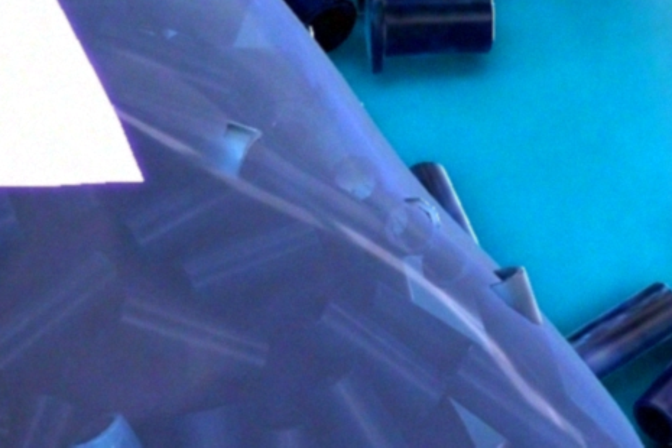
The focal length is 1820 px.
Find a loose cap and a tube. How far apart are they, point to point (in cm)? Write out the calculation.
Loose cap: pixel (468, 22), depth ≈ 48.5 cm
Tube: pixel (629, 320), depth ≈ 41.6 cm
Offset in the image plane ≈ 7.5 cm
Depth offset = 48.5 - 41.6 = 6.9 cm
Total distance = sqrt(offset in the image plane^2 + depth offset^2) = sqrt(7.5^2 + 6.9^2) = 10.2 cm
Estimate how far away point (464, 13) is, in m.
0.485
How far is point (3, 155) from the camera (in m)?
0.344
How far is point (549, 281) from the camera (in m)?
0.440
